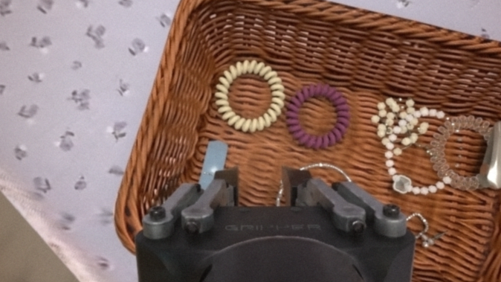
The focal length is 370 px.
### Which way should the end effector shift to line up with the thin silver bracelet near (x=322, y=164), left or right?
Right

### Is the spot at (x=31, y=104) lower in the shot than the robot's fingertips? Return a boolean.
False

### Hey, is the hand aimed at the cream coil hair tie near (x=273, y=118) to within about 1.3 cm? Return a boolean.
False

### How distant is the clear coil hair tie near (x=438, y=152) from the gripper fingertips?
Approximately 13.9 cm

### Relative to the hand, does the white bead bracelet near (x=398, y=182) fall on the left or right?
Right

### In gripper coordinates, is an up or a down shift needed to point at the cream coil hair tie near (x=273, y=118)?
Up

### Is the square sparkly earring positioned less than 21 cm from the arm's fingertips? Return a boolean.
True

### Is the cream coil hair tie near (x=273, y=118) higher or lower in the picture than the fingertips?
Higher

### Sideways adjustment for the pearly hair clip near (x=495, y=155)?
16.6 cm right

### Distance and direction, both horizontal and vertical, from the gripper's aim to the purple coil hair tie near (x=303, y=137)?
3.5 cm right, 1.3 cm up

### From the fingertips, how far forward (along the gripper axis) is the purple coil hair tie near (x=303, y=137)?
Approximately 4.2 cm

